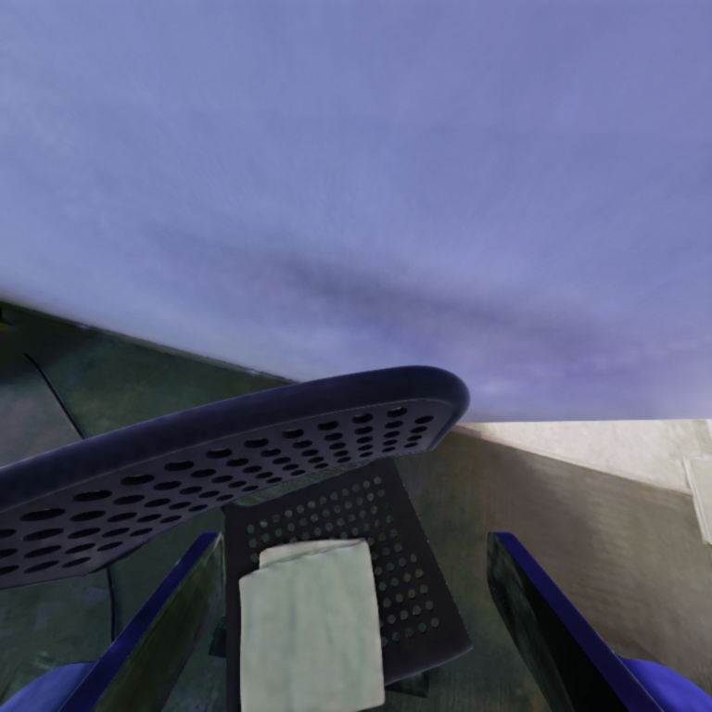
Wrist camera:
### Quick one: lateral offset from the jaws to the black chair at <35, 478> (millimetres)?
Best guess: 153 millimetres to the left.

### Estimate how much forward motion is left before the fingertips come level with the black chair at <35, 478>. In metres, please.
Something like 0.02 metres.

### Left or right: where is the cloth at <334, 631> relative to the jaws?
For the cloth at <334, 631>, it's left.

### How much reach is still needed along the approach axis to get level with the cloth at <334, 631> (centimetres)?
Something like 23 centimetres.

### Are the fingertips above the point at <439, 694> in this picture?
Yes.

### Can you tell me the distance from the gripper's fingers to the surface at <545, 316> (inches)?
7 inches away.

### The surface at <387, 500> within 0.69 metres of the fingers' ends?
yes

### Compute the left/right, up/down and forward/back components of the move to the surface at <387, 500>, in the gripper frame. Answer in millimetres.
It's 59 millimetres to the right, 214 millimetres down and 304 millimetres forward.

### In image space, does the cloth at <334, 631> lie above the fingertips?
No.

